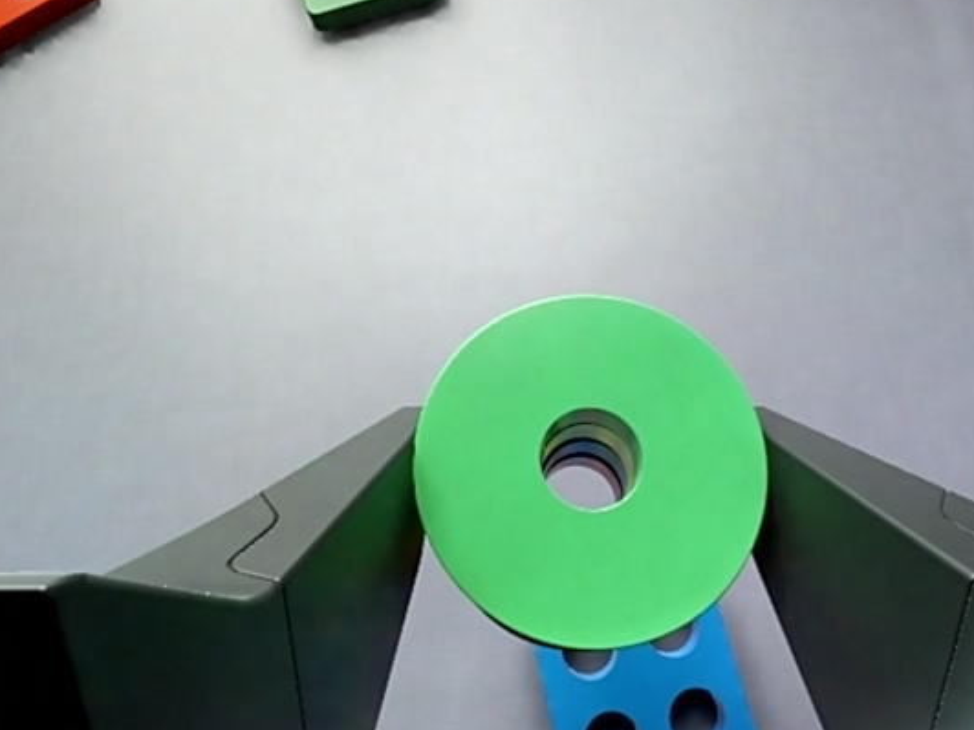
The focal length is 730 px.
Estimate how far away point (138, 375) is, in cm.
19.6
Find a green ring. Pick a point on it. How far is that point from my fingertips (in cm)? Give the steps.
Where the fingertips would meet: at (567, 441), depth ≈ 10.9 cm
Green ring: at (568, 579), depth ≈ 8.7 cm
Ahead = object depth - fingertip depth = 8.7 - 10.9 = -2.2 cm
Right of the fingertips ≈ 0.0 cm
Down from the fingertips ≈ 1.3 cm
Straight-line distance = sqrt(ahead^2 + right^2 + down^2) = sqrt((-2.2)^2 + 0.0^2 + 1.3^2) = 2.6 cm
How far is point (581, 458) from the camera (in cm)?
11.7
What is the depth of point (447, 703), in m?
0.17
